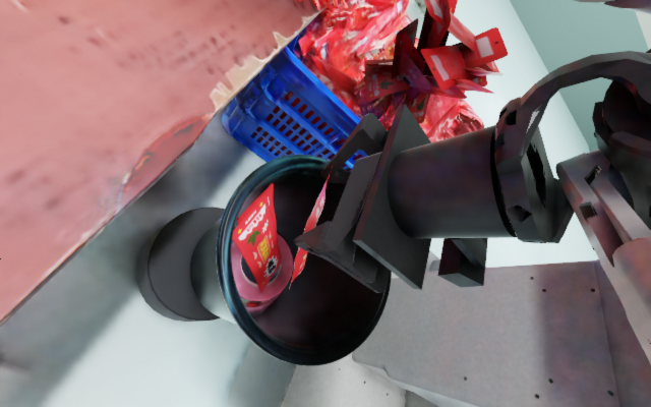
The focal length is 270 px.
How far does the red packet located at x=317, y=212 lie from the point of view of this shot?
0.240 metres
How far is point x=347, y=2 from where the picture was taken?
0.563 metres
what is distance of the blue crate located at x=263, y=99 to the camera
0.619 metres
Which is the closer of the two, the low stand located at x=156, y=277 or point x=570, y=78?
Point x=570, y=78
Give me the depth of point x=319, y=32.
0.573 metres
Where along the depth axis is point x=249, y=109, counting from the camera?
0.636 metres
